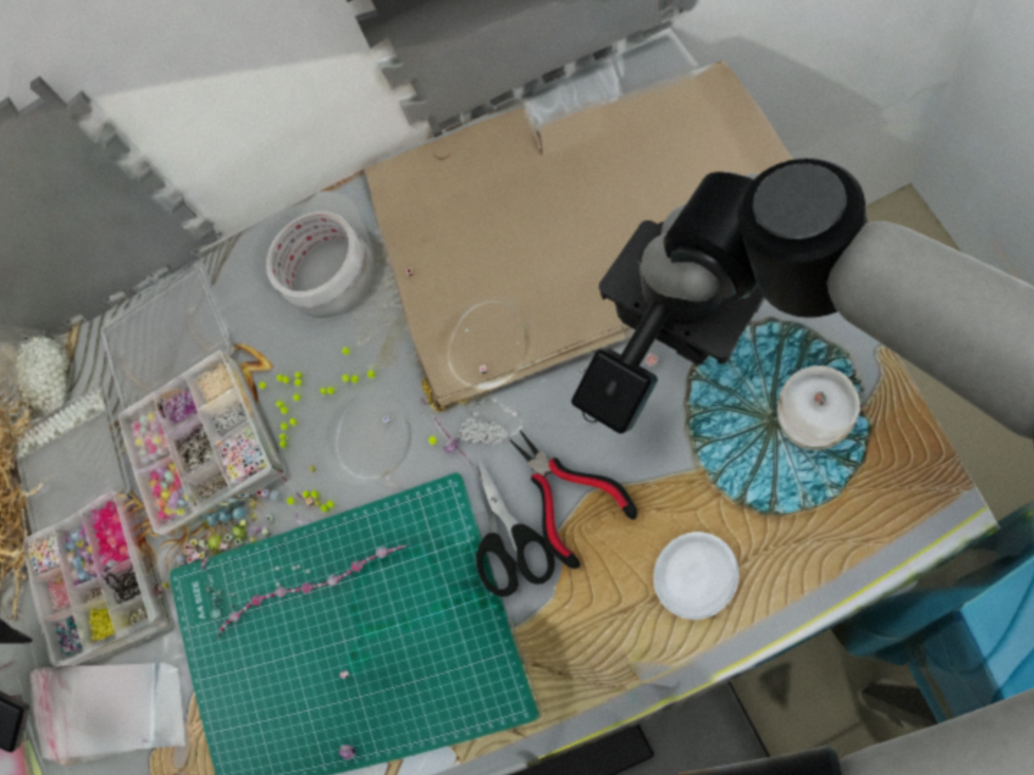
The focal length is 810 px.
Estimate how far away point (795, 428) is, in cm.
63.2
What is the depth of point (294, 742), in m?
0.60
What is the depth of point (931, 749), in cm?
21.3
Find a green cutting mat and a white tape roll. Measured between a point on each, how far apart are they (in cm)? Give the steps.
Green cutting mat: pixel (426, 640), depth ≈ 61.8 cm
White tape roll: pixel (333, 284), depth ≈ 73.1 cm
Difference in the image plane ≈ 30.6 cm
Depth difference = 73.1 - 61.8 = 11.3 cm
Straight-line distance = √(difference in the image plane² + depth difference²) = √(30.6² + 11.3²) = 32.6 cm
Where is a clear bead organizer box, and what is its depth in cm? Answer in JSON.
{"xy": [64, 474], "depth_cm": 75.6}
